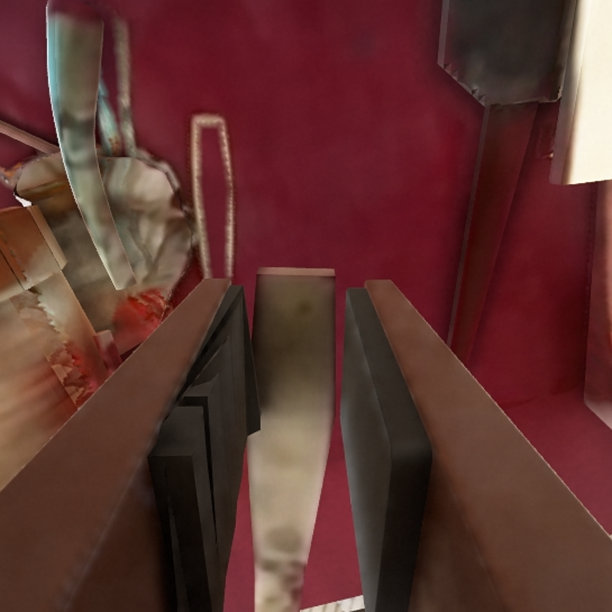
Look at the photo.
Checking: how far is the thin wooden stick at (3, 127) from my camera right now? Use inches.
6 in.
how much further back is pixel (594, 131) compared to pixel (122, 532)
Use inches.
4 in.
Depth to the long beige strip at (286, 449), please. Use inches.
3 in.
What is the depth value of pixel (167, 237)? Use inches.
7 in.
